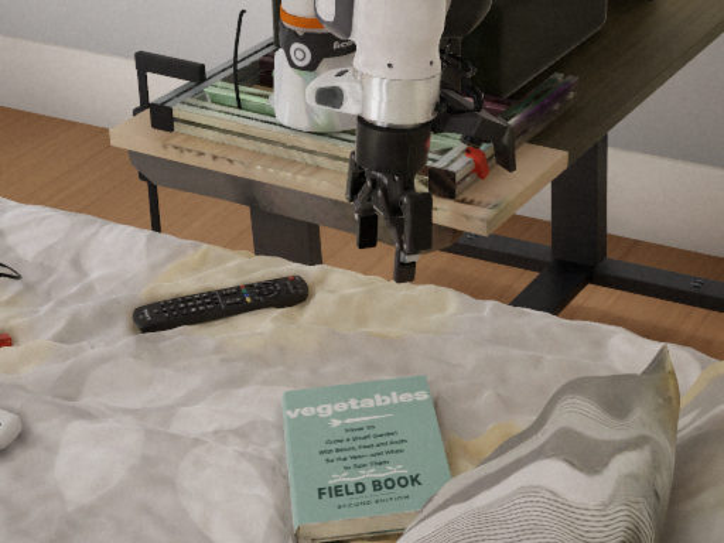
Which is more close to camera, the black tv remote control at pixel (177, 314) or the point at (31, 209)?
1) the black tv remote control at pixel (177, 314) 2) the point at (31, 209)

1) the black tv remote control at pixel (177, 314)

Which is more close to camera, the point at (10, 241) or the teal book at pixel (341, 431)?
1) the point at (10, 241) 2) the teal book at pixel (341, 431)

2) the teal book at pixel (341, 431)

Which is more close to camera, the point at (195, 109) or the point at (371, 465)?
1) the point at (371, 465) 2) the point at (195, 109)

1) the point at (371, 465)

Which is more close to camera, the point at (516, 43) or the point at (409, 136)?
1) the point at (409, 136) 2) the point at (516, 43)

1) the point at (409, 136)

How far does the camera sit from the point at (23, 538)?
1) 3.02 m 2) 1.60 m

2) 1.60 m

